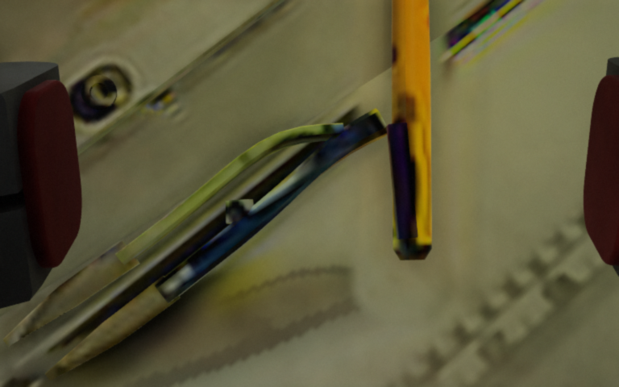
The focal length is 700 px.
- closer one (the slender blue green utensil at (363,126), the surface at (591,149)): surface at (591,149)
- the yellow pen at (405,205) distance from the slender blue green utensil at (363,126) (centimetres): 2.5
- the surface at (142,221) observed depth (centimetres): 19.7
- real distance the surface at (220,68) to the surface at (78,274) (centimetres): 7.0
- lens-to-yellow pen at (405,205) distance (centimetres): 18.9
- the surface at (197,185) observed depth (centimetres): 19.9
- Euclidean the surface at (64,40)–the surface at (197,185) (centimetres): 5.3
